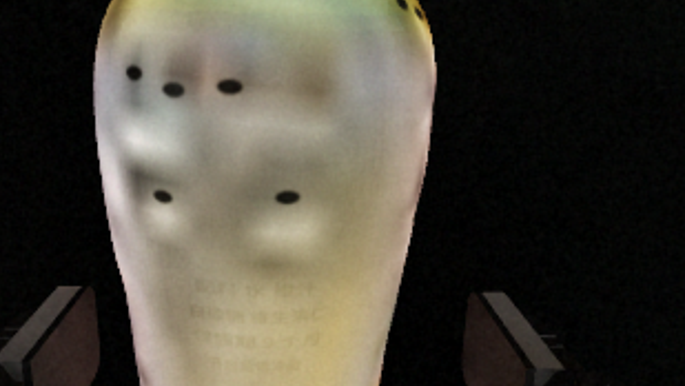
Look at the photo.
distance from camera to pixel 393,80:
0.111 meters
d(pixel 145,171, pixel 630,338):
0.153 meters
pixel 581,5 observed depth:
0.168 meters
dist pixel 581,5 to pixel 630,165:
0.044 meters
